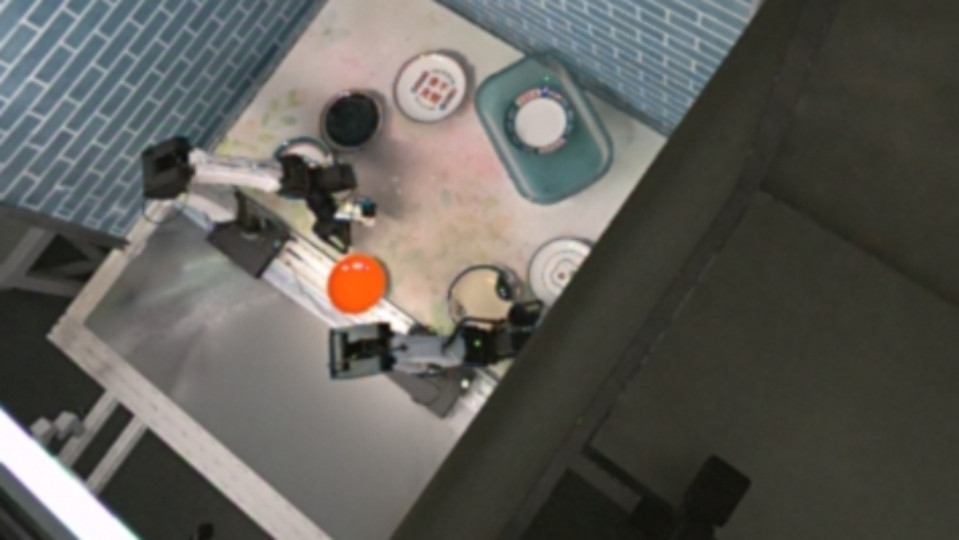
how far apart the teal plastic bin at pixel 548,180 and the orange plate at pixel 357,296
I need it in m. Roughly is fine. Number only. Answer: 0.6
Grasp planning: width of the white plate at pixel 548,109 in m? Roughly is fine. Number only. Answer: 0.2
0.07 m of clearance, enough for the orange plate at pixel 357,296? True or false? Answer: False
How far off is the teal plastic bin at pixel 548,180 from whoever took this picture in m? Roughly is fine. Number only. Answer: 1.6
